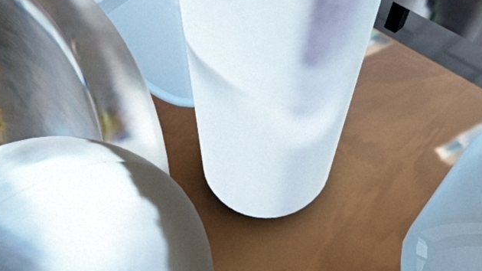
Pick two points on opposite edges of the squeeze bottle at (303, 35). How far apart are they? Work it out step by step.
Actual span ≈ 4.9 cm
Edges: (184, 33), (369, 37)
Apparent span = sqrt((369 - 184)^2 + (37 - 33)^2) = 185 px
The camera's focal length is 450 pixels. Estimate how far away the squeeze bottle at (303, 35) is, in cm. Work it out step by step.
Distance from the camera = focal length * actual span / apparent span = 450 * 4.9 / 185 = 11.9 cm
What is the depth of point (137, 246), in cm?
6.1
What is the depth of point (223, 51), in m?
0.116
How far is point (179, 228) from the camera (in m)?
0.068
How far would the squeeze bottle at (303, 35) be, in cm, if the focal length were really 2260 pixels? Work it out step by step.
Distance from the camera = focal length * actual span / apparent span = 2260 * 4.9 / 185 = 59.9 cm
